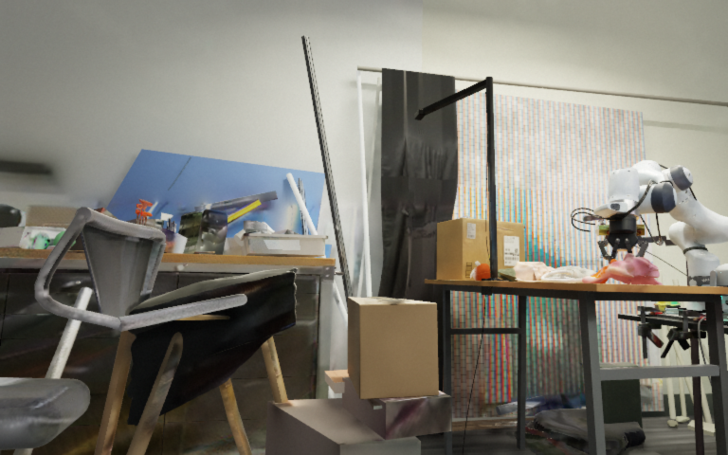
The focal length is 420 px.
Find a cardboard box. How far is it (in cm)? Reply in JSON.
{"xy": [394, 358], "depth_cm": 113.1}
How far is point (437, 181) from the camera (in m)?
2.59
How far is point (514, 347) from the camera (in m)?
2.63
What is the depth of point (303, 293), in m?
1.78
